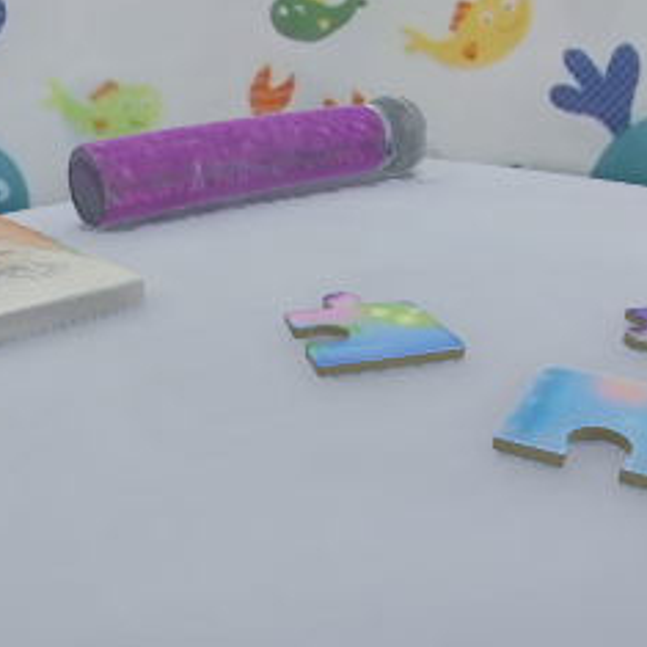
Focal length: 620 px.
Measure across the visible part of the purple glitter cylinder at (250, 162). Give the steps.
Physical span ≈ 3.7 cm
Edges: (243, 118), (255, 192)
Span in pixels = √((255 − 243)² + (192 − 118)²) = 75 px
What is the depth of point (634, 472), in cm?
6.9
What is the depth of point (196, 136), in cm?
27.0
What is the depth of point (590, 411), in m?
0.09
